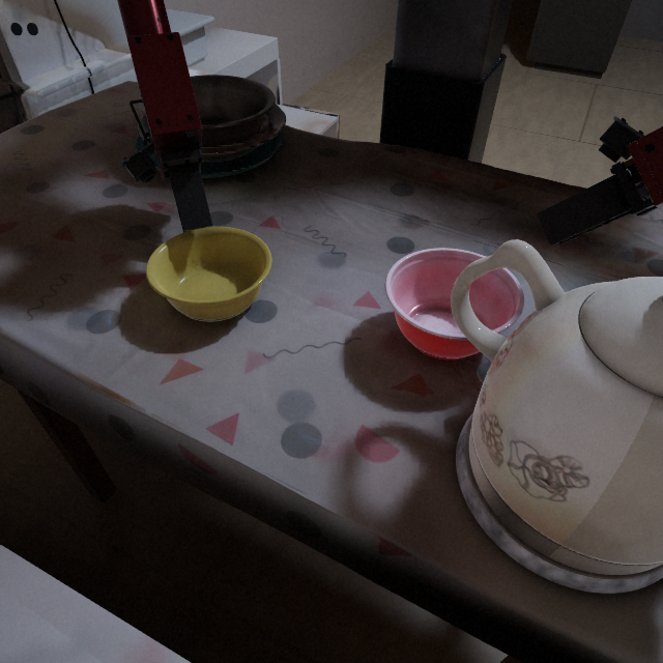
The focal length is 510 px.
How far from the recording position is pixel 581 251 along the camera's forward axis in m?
0.569

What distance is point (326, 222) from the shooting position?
0.605 metres

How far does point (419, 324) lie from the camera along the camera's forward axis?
0.405 meters

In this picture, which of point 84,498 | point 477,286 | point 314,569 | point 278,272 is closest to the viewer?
point 477,286

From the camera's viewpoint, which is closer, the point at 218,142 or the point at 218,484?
the point at 218,484

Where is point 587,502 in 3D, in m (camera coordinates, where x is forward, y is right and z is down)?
(0.263, 0.133, 0.089)

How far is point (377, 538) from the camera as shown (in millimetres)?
347

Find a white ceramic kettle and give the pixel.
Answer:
[548,430]

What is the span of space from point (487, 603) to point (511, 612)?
0.015m

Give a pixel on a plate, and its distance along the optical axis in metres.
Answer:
(274, 126), 0.709 metres

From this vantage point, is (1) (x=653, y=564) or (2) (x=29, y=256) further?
(2) (x=29, y=256)

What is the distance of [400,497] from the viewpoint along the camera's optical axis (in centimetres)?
36.2

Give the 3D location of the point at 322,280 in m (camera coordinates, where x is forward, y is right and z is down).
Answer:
(0.529, -0.009, -0.053)

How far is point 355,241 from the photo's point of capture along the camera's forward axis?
0.577 m

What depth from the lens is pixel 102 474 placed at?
1.076 meters

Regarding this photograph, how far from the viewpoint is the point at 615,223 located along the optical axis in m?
0.609

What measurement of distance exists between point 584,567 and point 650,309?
16.3 centimetres

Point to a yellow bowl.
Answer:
[204, 270]

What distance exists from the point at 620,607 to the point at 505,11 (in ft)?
2.674

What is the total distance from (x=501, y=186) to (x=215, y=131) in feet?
1.232
